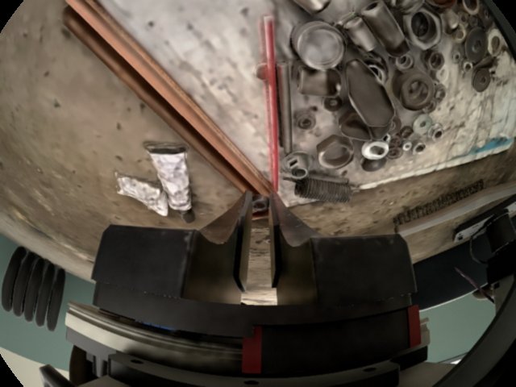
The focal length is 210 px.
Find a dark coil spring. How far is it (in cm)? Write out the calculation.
Location: (322, 188)
Edge pixels: (318, 199), (321, 179)
Size in the image = sqrt((321 - 318)^2 + (199 - 179)^2) = 20 px
Real size ≈ 1.6 cm
Distance = focal length * real size / size in the image = 210 * 1.6 / 20 = 16.8 cm
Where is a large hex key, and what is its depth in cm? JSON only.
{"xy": [164, 88], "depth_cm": 9.1}
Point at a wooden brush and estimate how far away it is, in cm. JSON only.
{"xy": [456, 209], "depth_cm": 16.0}
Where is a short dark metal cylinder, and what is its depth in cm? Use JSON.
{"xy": [319, 83], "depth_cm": 8.6}
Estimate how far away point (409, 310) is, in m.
0.026
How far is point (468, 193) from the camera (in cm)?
15.9
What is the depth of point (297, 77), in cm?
9.6
